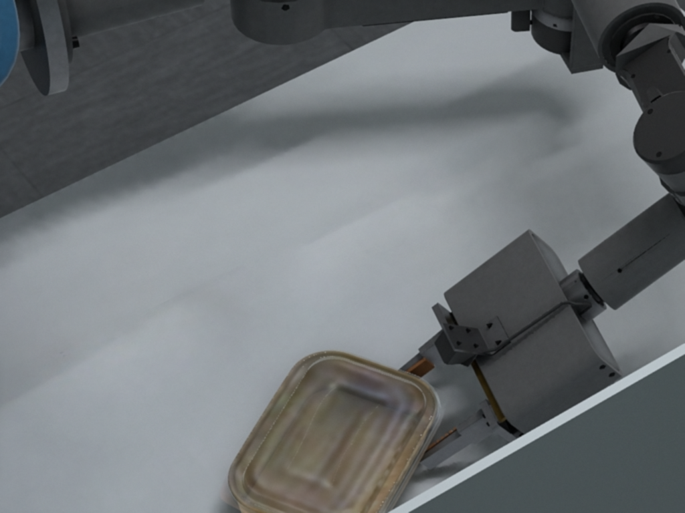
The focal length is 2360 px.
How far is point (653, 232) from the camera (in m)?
1.711
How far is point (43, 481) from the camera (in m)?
1.775
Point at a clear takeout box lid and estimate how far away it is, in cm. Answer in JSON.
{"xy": [372, 425], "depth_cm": 175.1}
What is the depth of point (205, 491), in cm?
176.7
